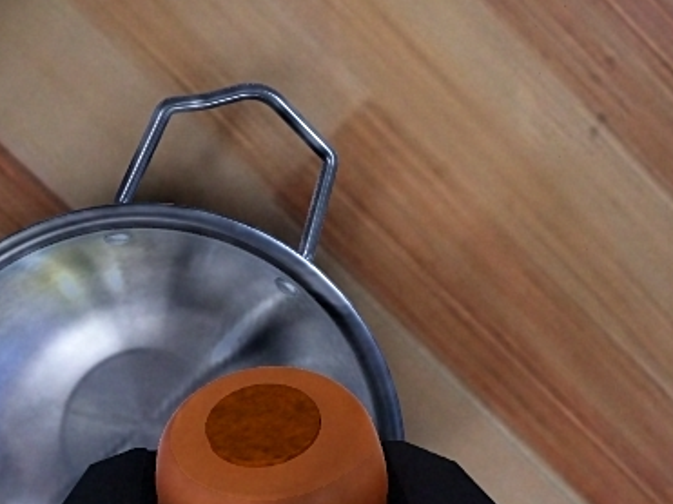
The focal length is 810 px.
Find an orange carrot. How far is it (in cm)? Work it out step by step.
Location: (247, 486)
Edge pixels: (156, 491), (387, 491)
Apparent size = 387 - 156 = 231 px
Actual size ≈ 3.1 cm
Depth = focal length × actual size / apparent size = 810 × 3.1 / 231 = 10.9 cm
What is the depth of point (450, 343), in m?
0.17
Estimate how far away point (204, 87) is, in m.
0.17
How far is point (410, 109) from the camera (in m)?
0.17
